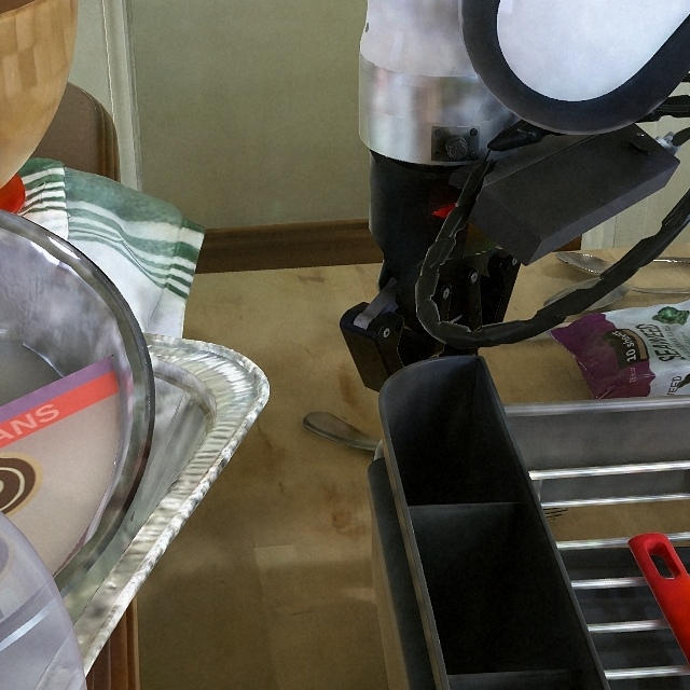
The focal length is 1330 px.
Along the camera's viewing axis, the spot at pixel (x=688, y=262) is 105.7 centimetres out.
In the comparison between the spot at pixel (x=529, y=177) and the utensil caddy located at (x=500, y=582), the closer to the camera is the utensil caddy located at (x=500, y=582).
The camera's distance to the red spatula located at (x=645, y=547) comes out to 63.8 centimetres.
By my estimate, the spot at pixel (x=481, y=534) is 53.5 centimetres from the camera.
Between the spot at pixel (x=515, y=88) and the small spoon located at (x=593, y=268), the object deeper in the scene is the small spoon located at (x=593, y=268).
The range from the camera to the spot at pixel (x=391, y=249) is 70.1 centimetres.
A straight line from the utensil caddy located at (x=500, y=582) to the spot at pixel (x=647, y=591) would be 14.0 centimetres long.
Straight-line distance, the red spatula located at (x=645, y=547) to the spot at pixel (x=481, y=534): 13.8 centimetres.
